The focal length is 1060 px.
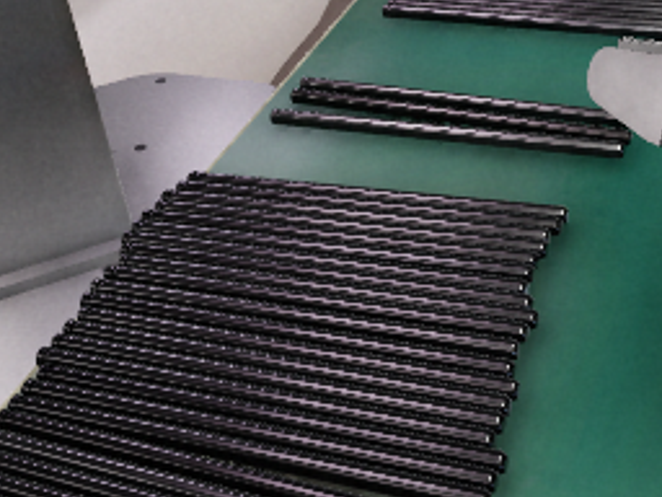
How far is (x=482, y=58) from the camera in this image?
1.843 ft

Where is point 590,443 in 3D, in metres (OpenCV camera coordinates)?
(0.085, 0.063, 0.340)

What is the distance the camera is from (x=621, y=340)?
37.6 centimetres

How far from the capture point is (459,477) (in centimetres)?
32.8

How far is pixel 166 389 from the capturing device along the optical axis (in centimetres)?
37.6

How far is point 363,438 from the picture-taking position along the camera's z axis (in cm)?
34.7

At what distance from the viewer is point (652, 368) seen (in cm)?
36.3

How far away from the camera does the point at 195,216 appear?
0.460 metres

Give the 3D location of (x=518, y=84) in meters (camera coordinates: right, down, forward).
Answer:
(0.096, -0.084, 0.535)

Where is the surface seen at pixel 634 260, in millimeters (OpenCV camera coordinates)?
(120, 5, 411)

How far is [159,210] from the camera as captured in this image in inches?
18.39

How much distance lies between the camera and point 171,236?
45.0 centimetres

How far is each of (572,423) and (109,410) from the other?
158 mm
